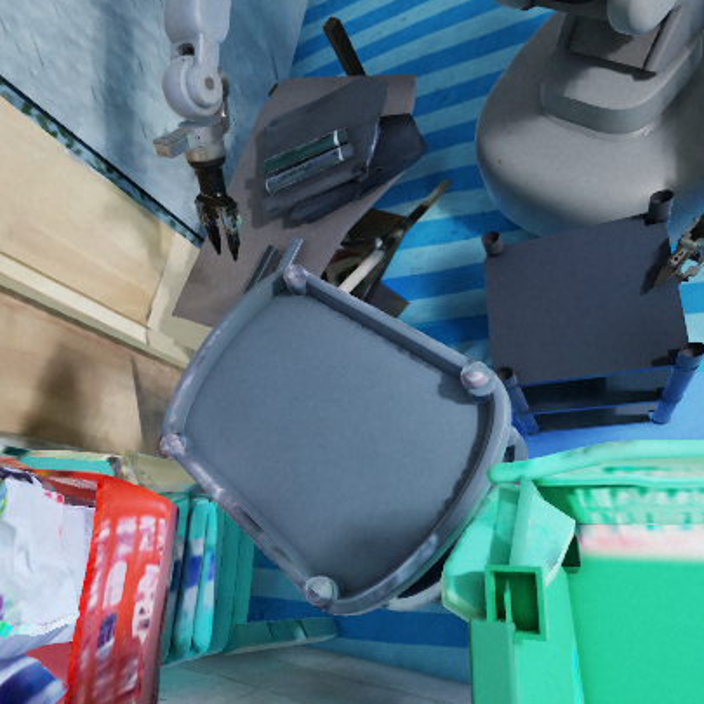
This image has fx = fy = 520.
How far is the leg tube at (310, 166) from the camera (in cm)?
112.3
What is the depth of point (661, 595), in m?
0.396
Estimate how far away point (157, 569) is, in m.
0.650
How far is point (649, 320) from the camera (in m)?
0.795
